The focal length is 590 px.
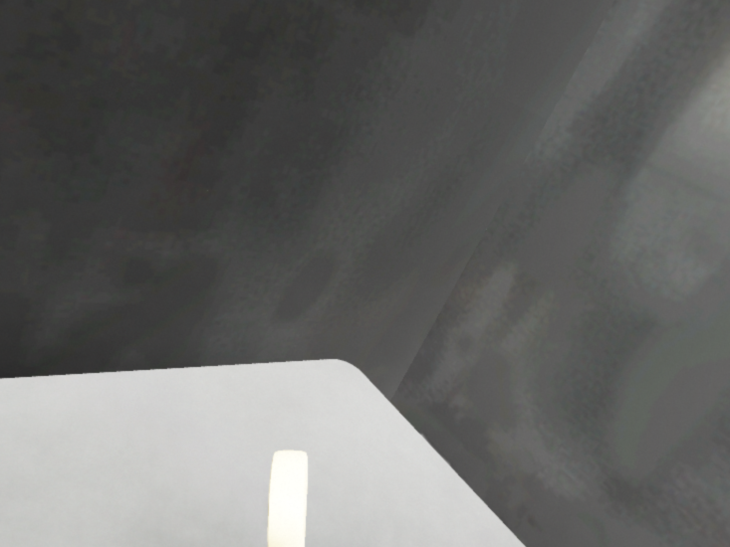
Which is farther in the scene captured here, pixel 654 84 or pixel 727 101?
pixel 654 84

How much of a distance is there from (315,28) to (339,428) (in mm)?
526

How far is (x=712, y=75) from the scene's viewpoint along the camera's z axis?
1009 millimetres

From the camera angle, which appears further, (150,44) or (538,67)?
(538,67)

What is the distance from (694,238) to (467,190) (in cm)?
38.6

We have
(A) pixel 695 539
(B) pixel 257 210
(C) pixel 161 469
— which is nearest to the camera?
(C) pixel 161 469

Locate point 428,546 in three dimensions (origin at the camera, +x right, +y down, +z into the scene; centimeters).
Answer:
(4.6, 20.2, 43.8)

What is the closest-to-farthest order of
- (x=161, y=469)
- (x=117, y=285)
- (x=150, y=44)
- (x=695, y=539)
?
1. (x=161, y=469)
2. (x=150, y=44)
3. (x=117, y=285)
4. (x=695, y=539)

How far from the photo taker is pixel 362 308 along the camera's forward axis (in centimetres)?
116.8

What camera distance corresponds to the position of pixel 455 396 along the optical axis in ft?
4.295

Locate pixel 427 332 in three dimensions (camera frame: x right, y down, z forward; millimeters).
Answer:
(140, 137, 1368)

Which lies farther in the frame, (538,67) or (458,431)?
(458,431)

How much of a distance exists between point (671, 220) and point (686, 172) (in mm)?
80

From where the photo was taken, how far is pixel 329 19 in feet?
2.578

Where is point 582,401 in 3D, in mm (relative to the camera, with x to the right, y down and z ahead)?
(395, 236, 1118)

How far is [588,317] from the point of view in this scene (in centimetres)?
112.1

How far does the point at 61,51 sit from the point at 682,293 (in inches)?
38.12

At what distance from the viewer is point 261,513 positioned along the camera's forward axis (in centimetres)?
39.3

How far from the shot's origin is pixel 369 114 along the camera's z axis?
0.916 m

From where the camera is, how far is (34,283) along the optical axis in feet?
2.372

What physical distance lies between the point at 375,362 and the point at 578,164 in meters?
0.567

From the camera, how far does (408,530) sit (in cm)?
44.3

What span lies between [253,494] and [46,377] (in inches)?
6.85
